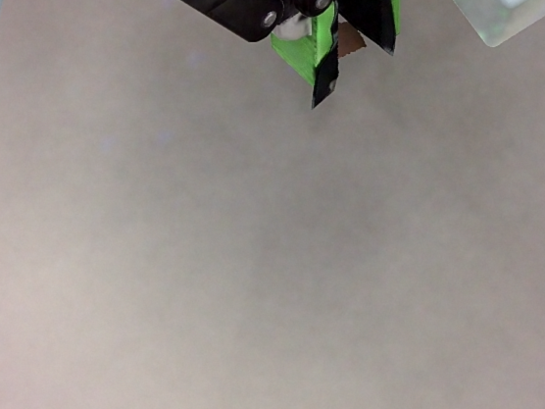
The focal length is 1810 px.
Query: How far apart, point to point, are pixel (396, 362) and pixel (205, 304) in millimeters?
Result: Straight line: 58 mm.
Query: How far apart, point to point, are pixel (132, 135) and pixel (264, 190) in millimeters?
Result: Straight line: 47 mm.
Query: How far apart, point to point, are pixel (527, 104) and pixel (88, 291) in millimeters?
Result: Straight line: 147 mm.
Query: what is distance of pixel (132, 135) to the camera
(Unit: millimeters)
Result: Estimated at 560 mm.
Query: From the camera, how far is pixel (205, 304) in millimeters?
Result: The depth is 524 mm.
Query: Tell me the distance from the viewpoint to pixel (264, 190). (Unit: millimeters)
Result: Pixel (264, 190) sits about 546 mm away.
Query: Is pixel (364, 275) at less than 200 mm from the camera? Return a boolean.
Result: false
